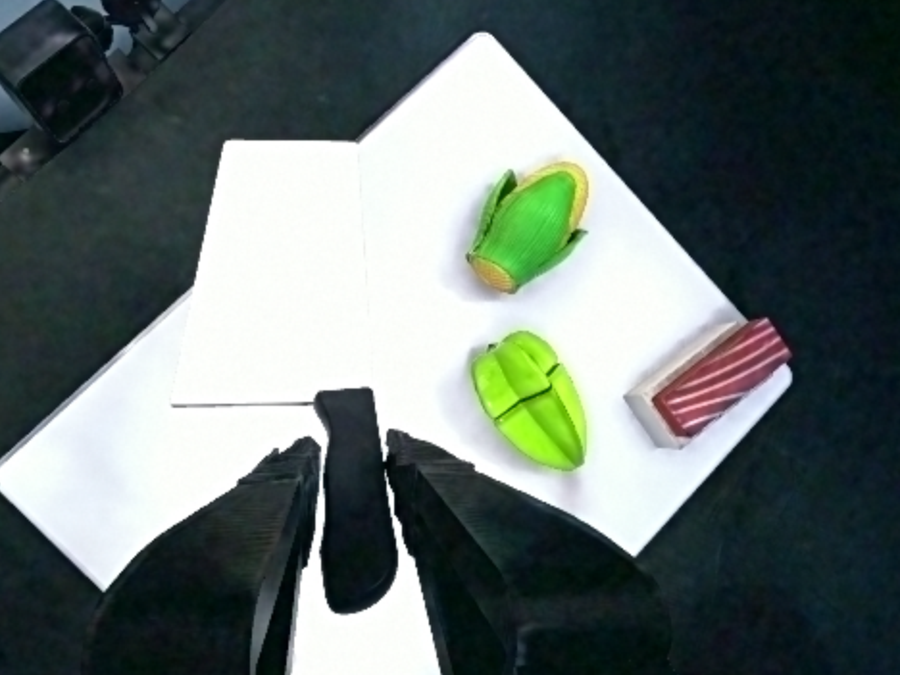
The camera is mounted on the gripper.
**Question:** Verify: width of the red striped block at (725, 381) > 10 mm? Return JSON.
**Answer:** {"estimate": true}

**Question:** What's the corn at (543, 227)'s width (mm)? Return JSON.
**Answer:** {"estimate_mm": 34}

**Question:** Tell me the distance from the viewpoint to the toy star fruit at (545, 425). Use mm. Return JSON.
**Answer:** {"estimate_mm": 295}

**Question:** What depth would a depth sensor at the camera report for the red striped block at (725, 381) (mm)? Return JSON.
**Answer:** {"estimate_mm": 311}

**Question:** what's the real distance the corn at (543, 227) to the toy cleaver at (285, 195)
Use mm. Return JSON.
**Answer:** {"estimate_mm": 152}

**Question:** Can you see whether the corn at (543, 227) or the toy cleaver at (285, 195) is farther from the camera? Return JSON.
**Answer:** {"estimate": "corn"}

